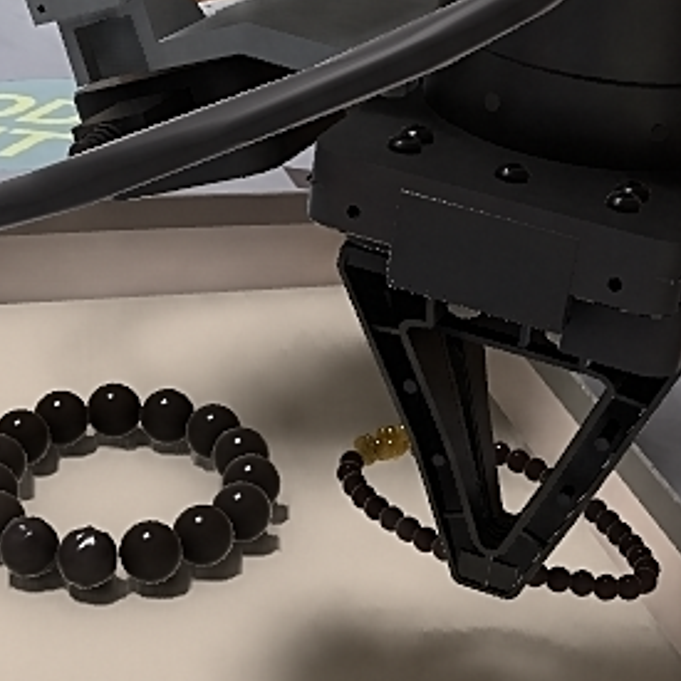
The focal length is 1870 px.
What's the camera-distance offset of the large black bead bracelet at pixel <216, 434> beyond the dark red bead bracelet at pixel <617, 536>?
approximately 10.9 centimetres
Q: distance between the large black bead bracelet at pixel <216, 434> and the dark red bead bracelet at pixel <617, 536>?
approximately 14.4 centimetres
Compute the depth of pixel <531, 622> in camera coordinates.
approximately 45.4 centimetres
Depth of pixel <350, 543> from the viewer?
approximately 48.2 centimetres
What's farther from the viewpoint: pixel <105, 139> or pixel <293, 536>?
pixel <293, 536>
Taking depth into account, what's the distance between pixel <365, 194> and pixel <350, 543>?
approximately 19.0 centimetres
